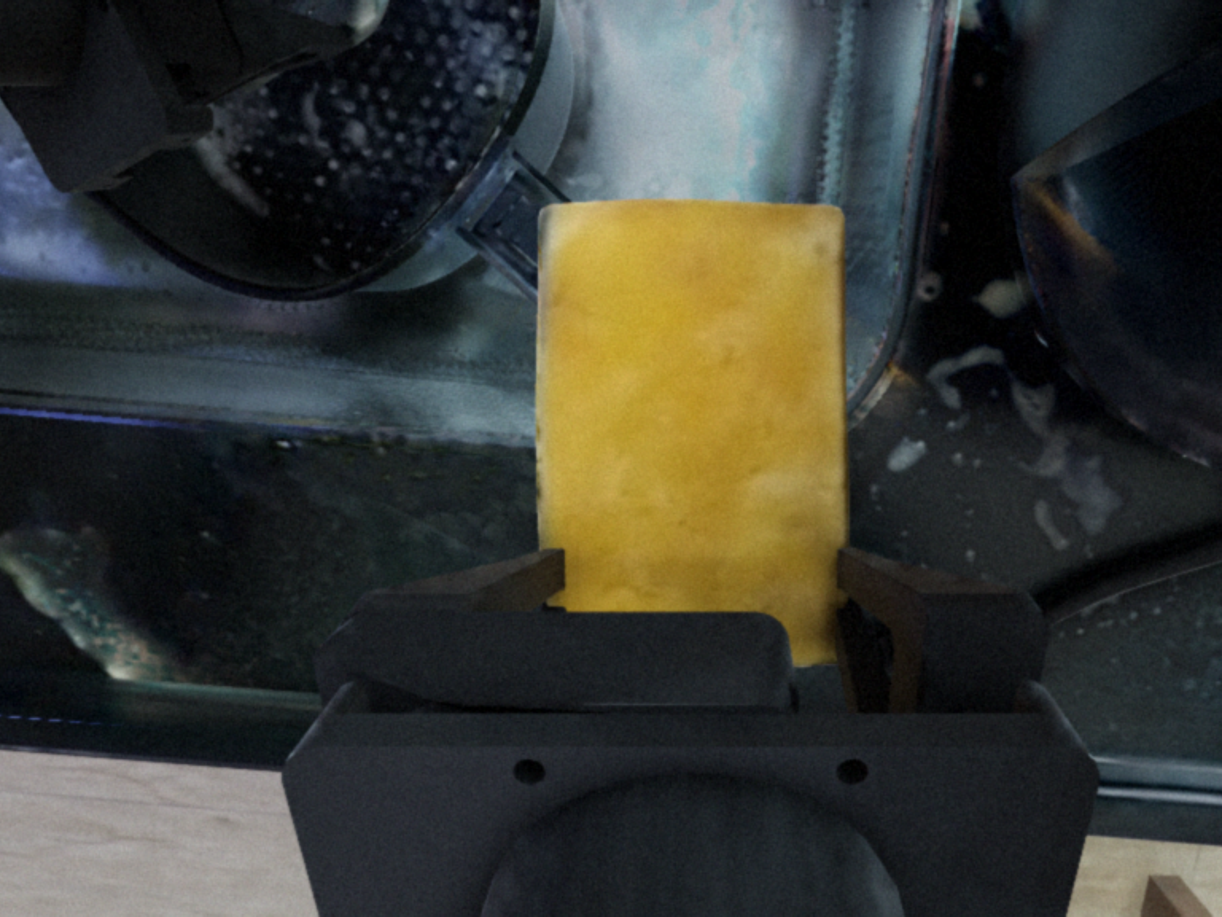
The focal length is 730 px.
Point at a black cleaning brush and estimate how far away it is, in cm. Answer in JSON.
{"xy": [1074, 604], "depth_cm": 26.6}
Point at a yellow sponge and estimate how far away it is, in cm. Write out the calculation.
Position in the image: (702, 489)
Endpoints: (536, 433), (847, 433)
Apparent span = 847 - 536 = 311 px
Real span ≈ 7.4 cm
Depth = focal length * real span / apparent span = 730 * 7.4 / 311 = 17.4 cm
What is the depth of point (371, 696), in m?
0.11
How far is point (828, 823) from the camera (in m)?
0.09
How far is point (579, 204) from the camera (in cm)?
16.7
